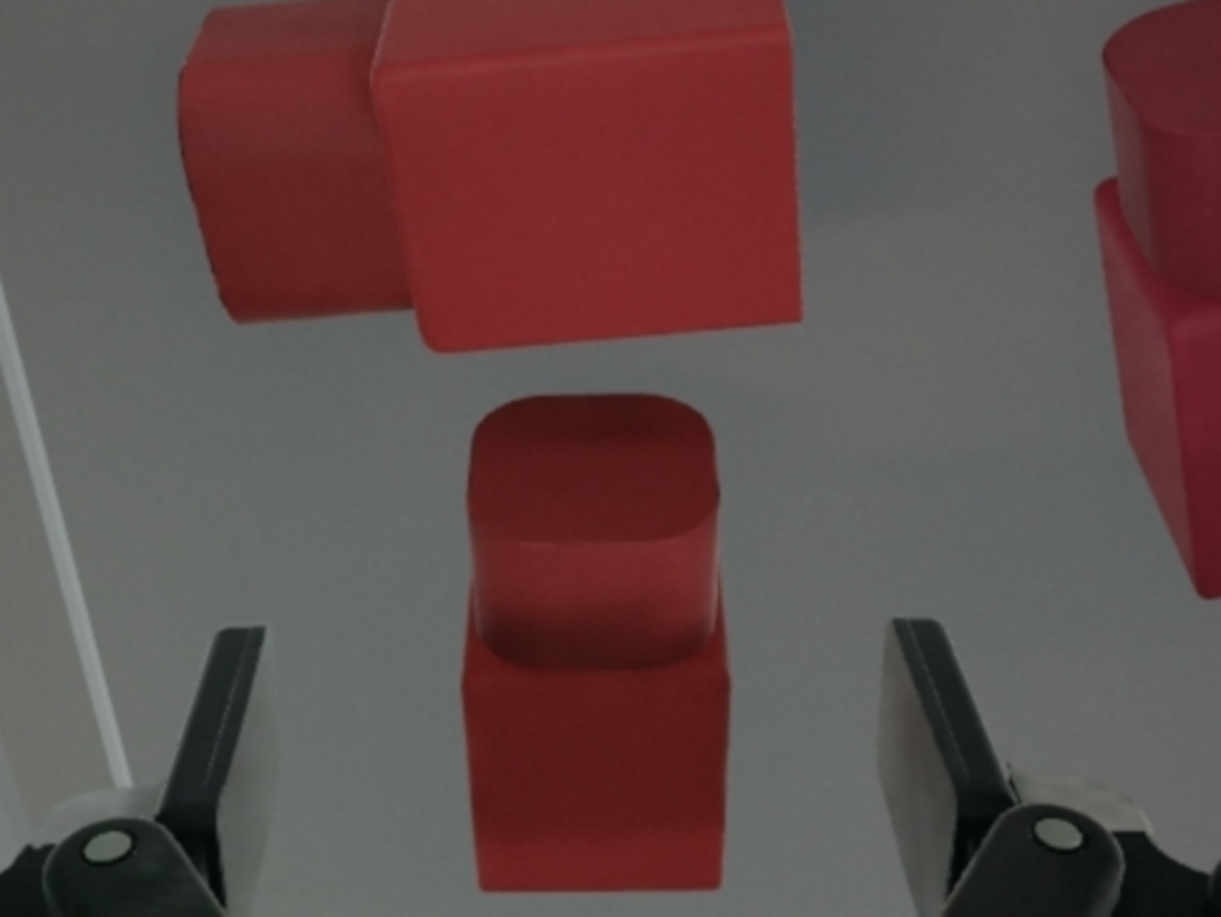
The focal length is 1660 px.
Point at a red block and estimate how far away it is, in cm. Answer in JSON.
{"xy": [610, 573], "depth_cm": 18.4}
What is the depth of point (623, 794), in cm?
20.2
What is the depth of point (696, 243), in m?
0.158
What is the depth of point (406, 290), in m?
0.164
